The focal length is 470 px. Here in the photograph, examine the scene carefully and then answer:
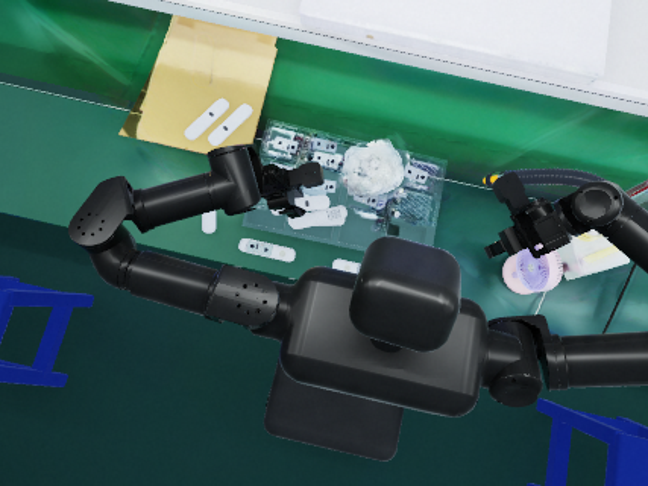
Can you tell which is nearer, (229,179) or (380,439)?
(229,179)

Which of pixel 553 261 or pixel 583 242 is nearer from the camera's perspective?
pixel 553 261

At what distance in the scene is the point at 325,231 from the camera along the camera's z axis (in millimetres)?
1287

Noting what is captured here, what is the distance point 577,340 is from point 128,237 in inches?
31.22

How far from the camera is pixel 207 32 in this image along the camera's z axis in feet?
4.576

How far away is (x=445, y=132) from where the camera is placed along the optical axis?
1.384 meters

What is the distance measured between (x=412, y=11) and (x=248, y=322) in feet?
1.977

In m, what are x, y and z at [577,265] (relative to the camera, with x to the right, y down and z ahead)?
(0.641, 0.056, 1.196)

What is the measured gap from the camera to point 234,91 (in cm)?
135.5

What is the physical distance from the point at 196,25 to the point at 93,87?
1.157 ft

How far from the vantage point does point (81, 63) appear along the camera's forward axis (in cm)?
141.4

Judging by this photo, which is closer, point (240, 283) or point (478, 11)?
point (240, 283)

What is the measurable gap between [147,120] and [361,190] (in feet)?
2.065

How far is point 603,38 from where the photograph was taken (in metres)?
0.822

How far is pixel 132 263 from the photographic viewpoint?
0.822 m

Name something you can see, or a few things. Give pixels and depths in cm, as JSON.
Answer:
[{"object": "case", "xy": [340, 214], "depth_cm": 126.6}, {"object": "white remote back cover", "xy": [191, 131], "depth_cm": 132.1}, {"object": "tan cardboard sheet", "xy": [223, 69], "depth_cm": 137.0}]

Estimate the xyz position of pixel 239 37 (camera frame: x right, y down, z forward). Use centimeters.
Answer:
(-24.9, -60.2, 139.3)

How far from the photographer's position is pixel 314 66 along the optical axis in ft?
4.673
